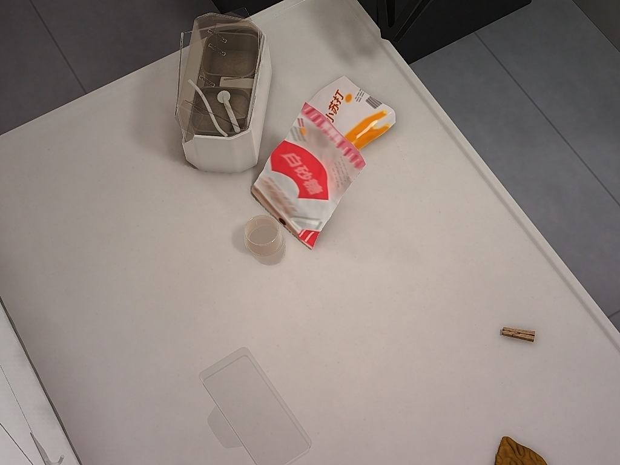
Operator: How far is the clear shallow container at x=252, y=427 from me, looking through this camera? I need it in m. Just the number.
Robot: 1.32
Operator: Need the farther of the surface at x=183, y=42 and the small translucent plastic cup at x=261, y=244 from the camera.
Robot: surface at x=183, y=42
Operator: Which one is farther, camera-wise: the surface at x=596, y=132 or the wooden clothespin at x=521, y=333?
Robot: surface at x=596, y=132
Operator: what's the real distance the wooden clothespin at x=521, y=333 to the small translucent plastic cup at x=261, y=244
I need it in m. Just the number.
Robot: 0.32
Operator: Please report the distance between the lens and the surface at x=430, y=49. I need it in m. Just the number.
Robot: 2.57
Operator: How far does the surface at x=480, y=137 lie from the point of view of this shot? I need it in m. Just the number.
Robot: 2.48
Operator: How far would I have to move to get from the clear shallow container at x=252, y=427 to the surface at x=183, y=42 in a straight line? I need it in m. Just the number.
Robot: 1.48
